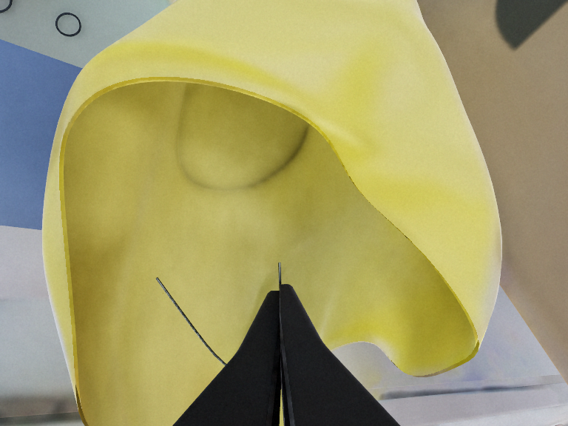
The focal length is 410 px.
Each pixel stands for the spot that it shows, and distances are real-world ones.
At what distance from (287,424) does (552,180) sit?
0.512 feet

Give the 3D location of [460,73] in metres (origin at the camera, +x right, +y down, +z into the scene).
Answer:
(0.099, -0.078, 0.227)

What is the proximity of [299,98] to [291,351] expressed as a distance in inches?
3.03

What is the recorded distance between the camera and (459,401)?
453mm

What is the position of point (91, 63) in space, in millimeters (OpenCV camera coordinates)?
(-59, -46, 125)

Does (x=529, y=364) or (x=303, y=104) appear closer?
(x=303, y=104)

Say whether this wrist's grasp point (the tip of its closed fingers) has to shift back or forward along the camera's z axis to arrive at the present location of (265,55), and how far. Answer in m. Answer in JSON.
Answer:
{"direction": "forward", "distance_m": 0.020}

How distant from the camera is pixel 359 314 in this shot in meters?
0.181

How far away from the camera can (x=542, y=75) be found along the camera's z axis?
0.192 metres

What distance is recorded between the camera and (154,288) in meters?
0.292

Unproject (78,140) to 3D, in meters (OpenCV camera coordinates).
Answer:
(-0.075, -0.027, 0.148)

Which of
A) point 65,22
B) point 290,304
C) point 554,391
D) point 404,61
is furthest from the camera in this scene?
point 554,391

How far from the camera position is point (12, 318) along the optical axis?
299 millimetres

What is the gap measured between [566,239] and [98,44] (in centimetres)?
28.1

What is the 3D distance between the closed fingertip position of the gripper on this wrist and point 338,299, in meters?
0.096

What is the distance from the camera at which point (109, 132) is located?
0.168 metres

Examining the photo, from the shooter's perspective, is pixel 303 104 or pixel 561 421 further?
pixel 561 421

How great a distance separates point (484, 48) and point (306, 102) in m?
0.151

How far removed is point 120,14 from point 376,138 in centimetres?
21.1

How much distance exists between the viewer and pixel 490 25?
0.724ft

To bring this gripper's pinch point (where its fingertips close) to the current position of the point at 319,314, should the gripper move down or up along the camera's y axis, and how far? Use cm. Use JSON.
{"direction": "down", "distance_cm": 3.5}

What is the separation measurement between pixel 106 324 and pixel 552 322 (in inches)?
7.79

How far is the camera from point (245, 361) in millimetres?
77

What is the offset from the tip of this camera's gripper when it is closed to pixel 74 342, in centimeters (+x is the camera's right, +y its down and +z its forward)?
(-6.9, 1.7, 1.9)

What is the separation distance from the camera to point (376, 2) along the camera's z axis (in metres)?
0.168

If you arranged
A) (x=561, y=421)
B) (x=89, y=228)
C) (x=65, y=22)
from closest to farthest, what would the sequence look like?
1. (x=89, y=228)
2. (x=65, y=22)
3. (x=561, y=421)

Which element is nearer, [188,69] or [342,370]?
[342,370]
